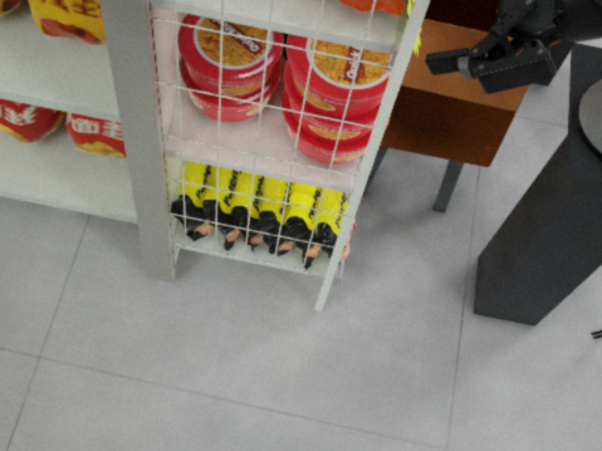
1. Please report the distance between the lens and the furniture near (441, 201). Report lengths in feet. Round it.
It's roughly 6 feet from the lens.
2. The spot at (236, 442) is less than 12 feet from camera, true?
Yes.
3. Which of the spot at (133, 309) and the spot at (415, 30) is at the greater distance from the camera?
The spot at (133, 309).
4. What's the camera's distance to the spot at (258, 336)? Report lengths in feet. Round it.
6 feet, roughly.
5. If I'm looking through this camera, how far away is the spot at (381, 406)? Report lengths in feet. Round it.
I'd say 5 feet.
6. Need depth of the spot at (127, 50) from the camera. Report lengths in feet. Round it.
Roughly 3 feet.
